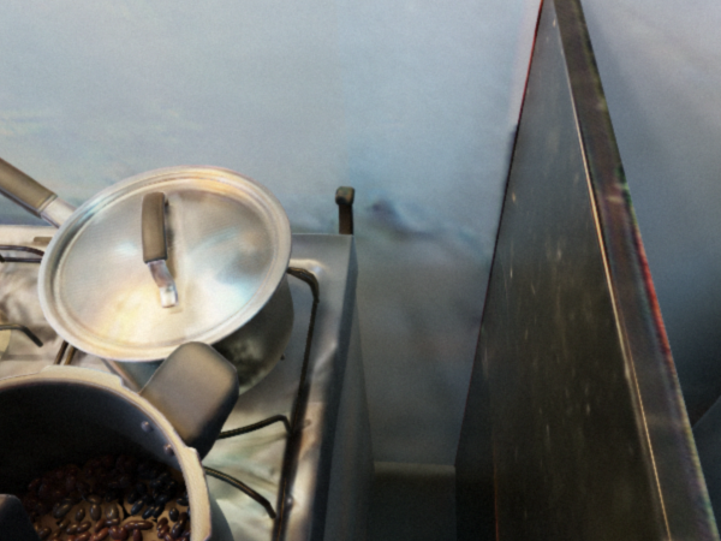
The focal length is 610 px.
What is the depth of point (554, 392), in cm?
42.8
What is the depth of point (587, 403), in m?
0.347
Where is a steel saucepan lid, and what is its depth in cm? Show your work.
Position in the image: (124, 256)
Edges: (39, 303), (289, 221)
Size in the image = √((289 - 39)² + (303 - 221)²) = 263 px
Physical size ≈ 18.2 cm
Depth = focal length × physical size / size in the image = 610 × 18.2 / 263 = 42.2 cm
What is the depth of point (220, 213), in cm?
46.9
